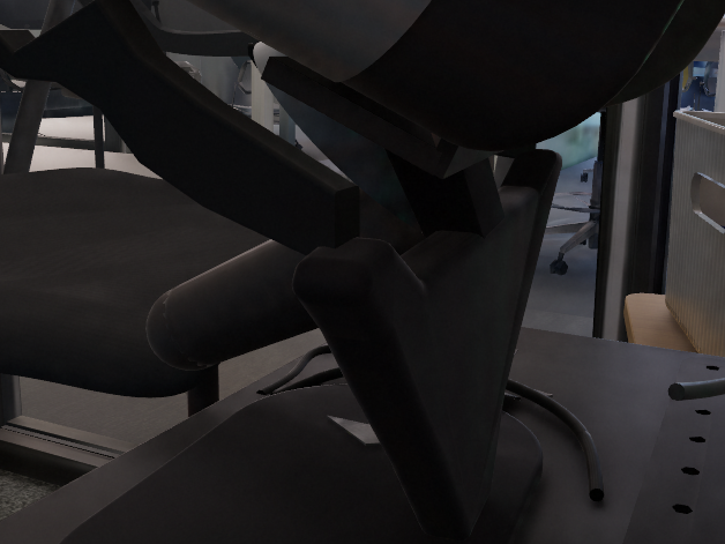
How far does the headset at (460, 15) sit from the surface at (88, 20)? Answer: 85 millimetres
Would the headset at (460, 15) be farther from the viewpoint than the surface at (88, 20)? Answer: no
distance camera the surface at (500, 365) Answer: 252 millimetres
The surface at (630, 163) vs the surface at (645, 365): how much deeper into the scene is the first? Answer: 805 millimetres
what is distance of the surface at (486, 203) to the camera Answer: 229 millimetres
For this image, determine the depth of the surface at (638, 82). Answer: 274 millimetres
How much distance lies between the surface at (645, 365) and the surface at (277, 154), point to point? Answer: 280 millimetres
